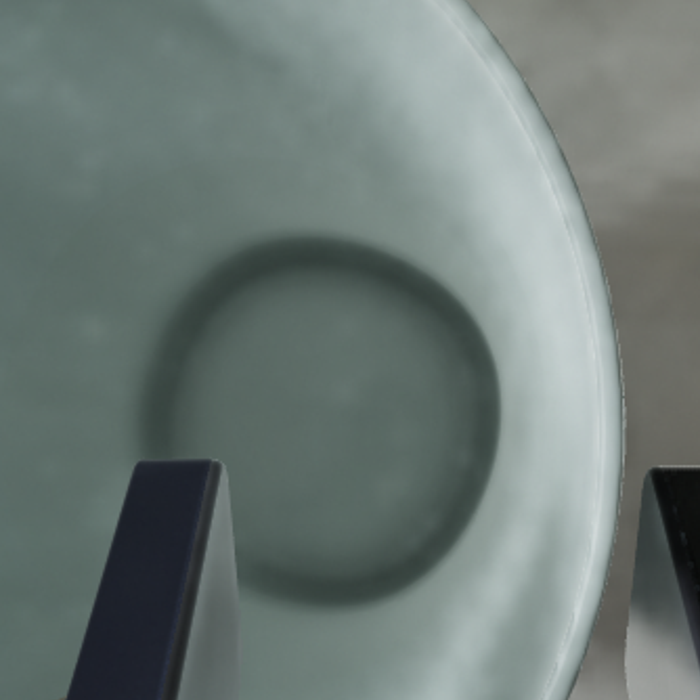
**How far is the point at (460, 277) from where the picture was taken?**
Close to 19.3cm.

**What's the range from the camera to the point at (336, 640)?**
The camera is 19.7cm from the point at (336, 640).

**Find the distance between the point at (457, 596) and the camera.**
17.2cm.

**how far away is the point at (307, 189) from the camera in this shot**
About 19.3cm.

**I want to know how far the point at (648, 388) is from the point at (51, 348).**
Best guess: 9.6cm.

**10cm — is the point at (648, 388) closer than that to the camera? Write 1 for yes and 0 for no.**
0

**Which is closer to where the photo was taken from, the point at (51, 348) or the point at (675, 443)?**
The point at (51, 348) sits closer.

